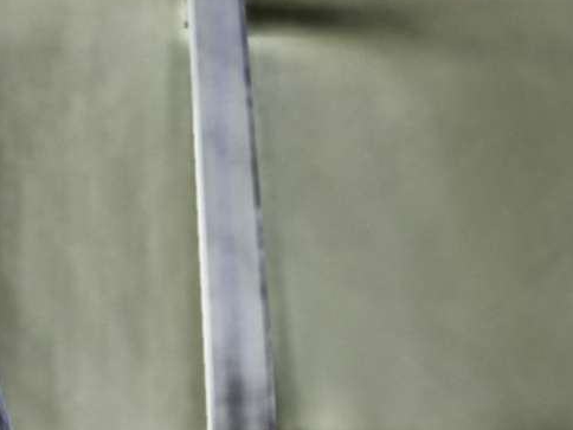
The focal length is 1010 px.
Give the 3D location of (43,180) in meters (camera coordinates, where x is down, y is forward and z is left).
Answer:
(-0.006, 0.174, 0.042)

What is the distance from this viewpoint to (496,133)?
0.601ft

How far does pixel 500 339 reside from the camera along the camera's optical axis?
0.17 meters

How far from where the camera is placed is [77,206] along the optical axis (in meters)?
0.17

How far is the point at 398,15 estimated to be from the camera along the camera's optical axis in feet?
0.64

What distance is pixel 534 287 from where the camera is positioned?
170 mm

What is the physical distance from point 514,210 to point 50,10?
0.306 ft

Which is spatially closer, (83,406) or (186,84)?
(83,406)

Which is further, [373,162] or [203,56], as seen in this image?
[373,162]

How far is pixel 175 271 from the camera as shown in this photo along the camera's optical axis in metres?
0.17

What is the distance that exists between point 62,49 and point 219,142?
2.26 inches

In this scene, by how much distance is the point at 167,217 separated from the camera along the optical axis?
172 mm

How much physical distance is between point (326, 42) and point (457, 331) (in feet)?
0.20

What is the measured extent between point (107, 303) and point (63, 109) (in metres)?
0.04

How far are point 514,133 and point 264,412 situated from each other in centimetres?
8.0

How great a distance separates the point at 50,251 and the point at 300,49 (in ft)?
0.20

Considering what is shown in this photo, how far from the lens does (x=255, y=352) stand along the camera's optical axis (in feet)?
0.43

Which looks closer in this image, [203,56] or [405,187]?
[203,56]

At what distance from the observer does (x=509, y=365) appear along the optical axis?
0.16 metres

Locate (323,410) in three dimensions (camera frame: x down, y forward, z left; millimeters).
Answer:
(30, 159, -6)

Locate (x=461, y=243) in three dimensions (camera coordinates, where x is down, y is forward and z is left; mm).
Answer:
(5, 173, -30)
